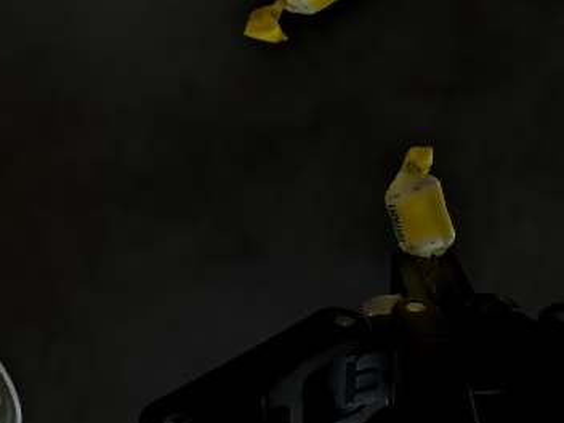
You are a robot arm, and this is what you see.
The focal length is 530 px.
[request] Depth-wise, how much farther is the sweet at pixel x=412, y=188 than the surface at x=209, y=406? Measure in centimetres. Answer in a sentence.
[reply] Measured from the camera, the sweet at pixel x=412, y=188 sits behind the surface at x=209, y=406 by 6.0 centimeters.
[request] From the camera's point of view, which is nearer: the surface at x=475, y=310 or the surface at x=125, y=136? Answer in a sentence.
[reply] Checking the surface at x=475, y=310 against the surface at x=125, y=136, the one with less depth is the surface at x=475, y=310.
[request] I'd like to know the distance between the surface at x=209, y=406 and the sweet at pixel x=412, y=188. Measure in centimetres. Answer in a sentence.
[reply] The vector from the surface at x=209, y=406 to the sweet at pixel x=412, y=188 has a length of 8.9 centimeters.
[request] Is it more than 7 centimeters from the camera to the surface at x=483, y=64?
[reply] Yes.
[request] What's the depth to the surface at x=58, y=40? Measure in centimetres. Answer in a sentence.
[reply] From the lens, the surface at x=58, y=40 is about 17.9 centimeters away.
[request] How far away does the surface at x=132, y=68 sit from the point where this was shot? Measure in centimetres. Answer in a sentence.
[reply] From the look of it, the surface at x=132, y=68 is 18.0 centimeters from the camera.
[request] Say the depth of the surface at x=120, y=100. Measure in centimetres. Answer in a sentence.
[reply] The distance between the camera and the surface at x=120, y=100 comes out to 18.4 centimeters.
